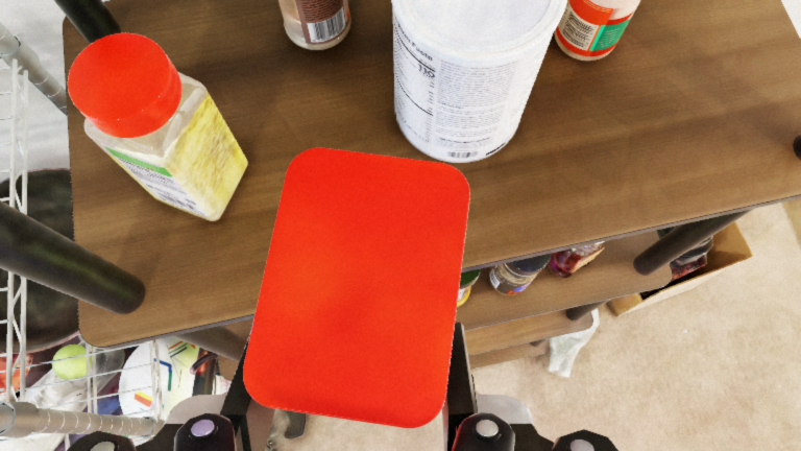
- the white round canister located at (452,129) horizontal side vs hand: Right
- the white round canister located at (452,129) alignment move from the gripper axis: 4.7 centimeters to the right; 1.7 centimeters down
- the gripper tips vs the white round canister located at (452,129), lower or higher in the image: Lower
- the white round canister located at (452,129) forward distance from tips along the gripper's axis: 26.6 centimeters
